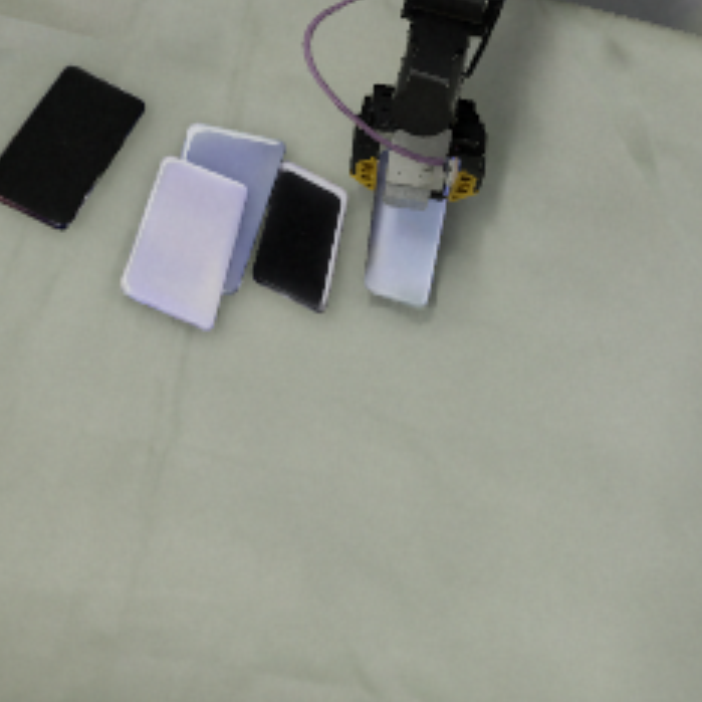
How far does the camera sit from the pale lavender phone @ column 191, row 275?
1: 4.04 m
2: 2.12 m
1: 4.04 m
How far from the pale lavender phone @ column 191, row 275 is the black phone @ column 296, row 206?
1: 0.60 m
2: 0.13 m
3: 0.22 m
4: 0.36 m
2: 0.13 m
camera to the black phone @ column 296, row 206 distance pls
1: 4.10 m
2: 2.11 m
1: 4.10 m
